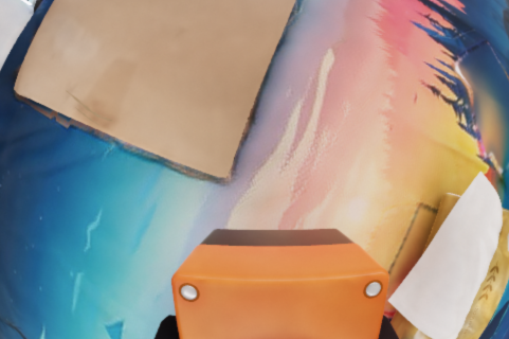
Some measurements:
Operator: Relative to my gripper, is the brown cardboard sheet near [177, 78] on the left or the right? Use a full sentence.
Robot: Horizontally, the brown cardboard sheet is offset from the gripper to the left.
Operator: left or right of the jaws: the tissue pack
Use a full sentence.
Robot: To reach the tissue pack, the hand has to go right.
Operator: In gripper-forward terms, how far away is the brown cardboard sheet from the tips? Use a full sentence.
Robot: Looking down the gripper's axis, the fingertips are behind the brown cardboard sheet by 11.8 cm.
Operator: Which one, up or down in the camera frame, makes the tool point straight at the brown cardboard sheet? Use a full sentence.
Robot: To point straight at the brown cardboard sheet, the robot's hand shifts in its camera picture up.
